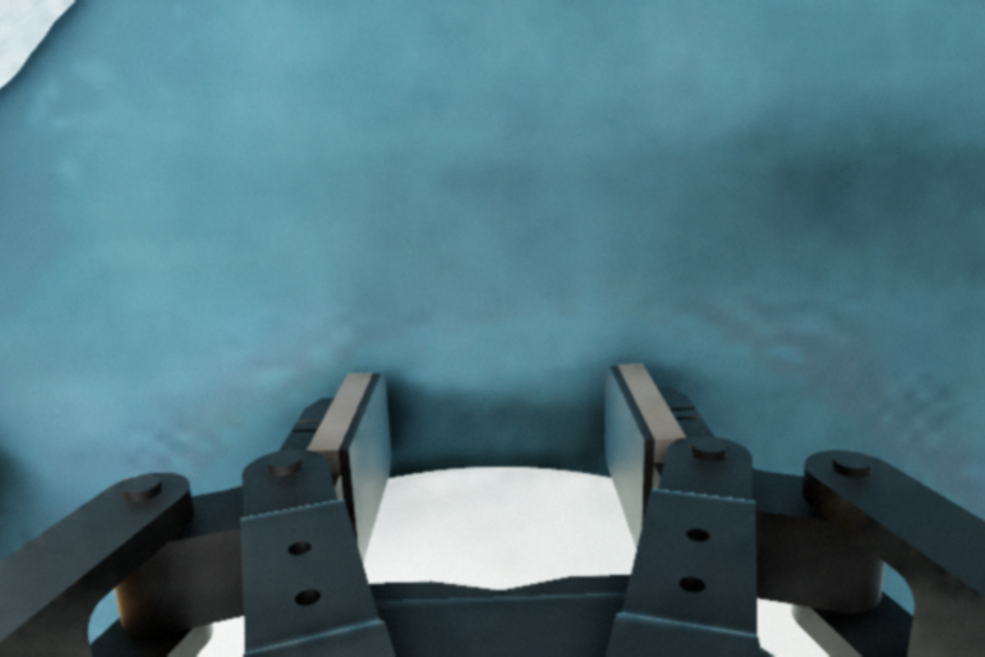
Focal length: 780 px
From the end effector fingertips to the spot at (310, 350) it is 4.0cm.
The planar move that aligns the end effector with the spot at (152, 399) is 6.9cm to the left and 0.3cm up.
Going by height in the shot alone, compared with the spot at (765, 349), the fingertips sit lower.
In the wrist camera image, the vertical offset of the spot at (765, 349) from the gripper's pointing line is 1.3cm up.
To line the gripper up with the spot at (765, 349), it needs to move 5.4cm to the right.
